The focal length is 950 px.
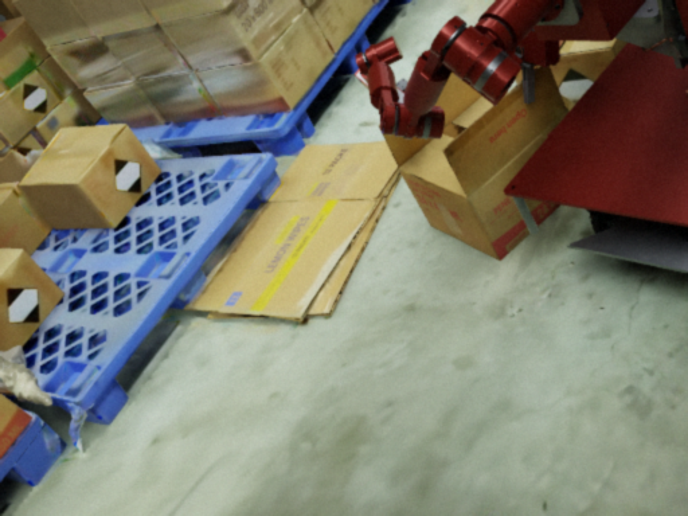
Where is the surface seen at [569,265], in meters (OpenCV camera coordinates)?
(0.520, 0.017, 2.194)

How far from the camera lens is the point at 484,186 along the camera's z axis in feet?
7.27

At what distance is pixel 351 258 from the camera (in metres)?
2.60

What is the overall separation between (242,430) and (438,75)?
3.457 ft

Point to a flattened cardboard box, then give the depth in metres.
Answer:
(329,218), 2.763 metres

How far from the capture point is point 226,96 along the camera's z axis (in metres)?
3.29

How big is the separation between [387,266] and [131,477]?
0.85 m

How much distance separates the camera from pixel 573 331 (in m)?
2.04

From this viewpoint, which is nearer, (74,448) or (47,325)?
(74,448)

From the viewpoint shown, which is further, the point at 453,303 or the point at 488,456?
the point at 453,303

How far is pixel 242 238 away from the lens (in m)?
2.92

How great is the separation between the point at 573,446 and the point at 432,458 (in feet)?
0.99

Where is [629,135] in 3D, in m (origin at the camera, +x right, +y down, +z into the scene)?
(0.603, -0.259, 2.006)

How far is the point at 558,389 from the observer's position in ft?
6.38

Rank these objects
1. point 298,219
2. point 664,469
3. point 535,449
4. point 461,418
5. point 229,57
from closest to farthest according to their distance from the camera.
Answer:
point 664,469
point 535,449
point 461,418
point 298,219
point 229,57

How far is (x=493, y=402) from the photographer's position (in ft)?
6.57

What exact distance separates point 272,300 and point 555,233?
79.2cm

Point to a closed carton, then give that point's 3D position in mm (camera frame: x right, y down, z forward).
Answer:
(78, 169), at (-864, -287, 3095)

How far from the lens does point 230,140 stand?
329.0cm
